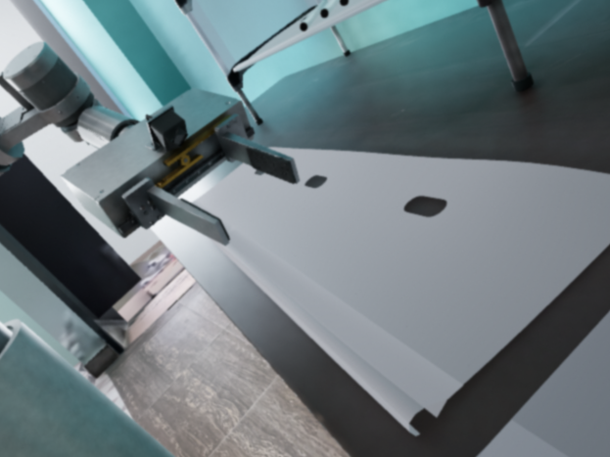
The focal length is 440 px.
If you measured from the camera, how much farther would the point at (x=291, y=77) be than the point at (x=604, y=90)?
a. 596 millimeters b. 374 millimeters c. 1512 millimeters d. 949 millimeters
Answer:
d
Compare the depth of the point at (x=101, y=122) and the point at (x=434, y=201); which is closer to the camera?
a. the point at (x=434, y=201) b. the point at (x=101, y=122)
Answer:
a
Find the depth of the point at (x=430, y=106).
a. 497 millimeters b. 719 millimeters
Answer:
a
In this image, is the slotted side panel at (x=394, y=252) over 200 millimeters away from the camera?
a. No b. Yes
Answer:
b
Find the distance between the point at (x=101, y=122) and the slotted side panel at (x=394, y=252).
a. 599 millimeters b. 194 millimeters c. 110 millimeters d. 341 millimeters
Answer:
d
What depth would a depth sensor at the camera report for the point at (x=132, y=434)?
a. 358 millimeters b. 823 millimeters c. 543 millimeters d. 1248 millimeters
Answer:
a
